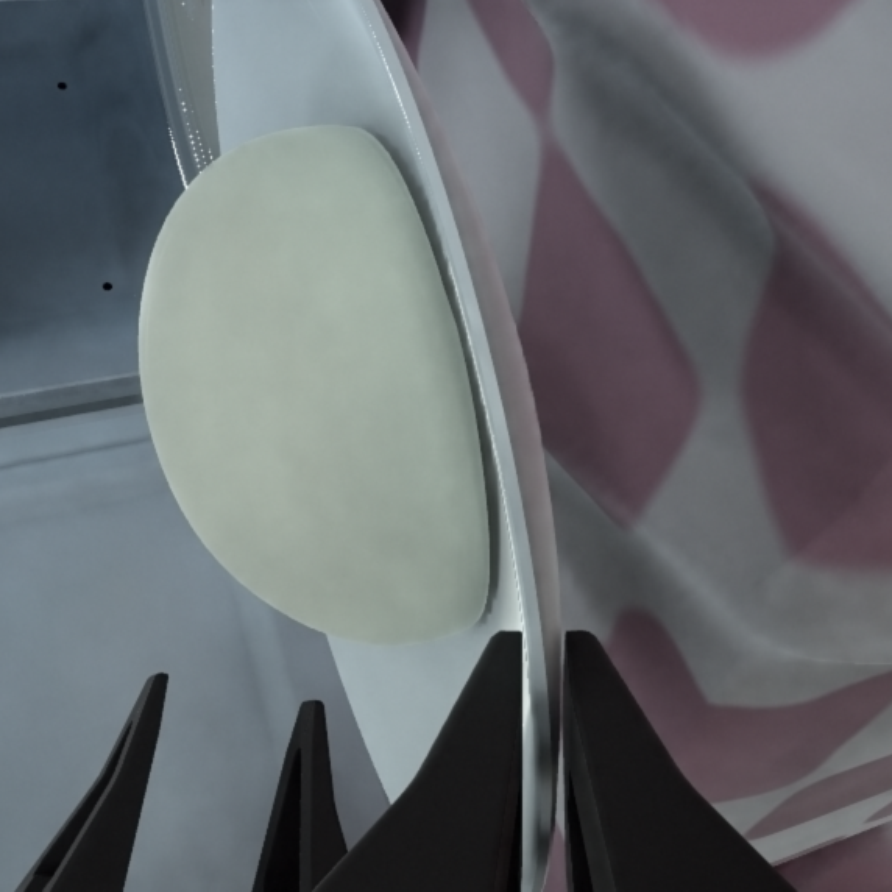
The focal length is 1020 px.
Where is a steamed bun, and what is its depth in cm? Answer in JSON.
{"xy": [293, 401], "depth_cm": 12.3}
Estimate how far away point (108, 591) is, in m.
0.483
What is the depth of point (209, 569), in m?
0.499
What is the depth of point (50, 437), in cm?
50.3
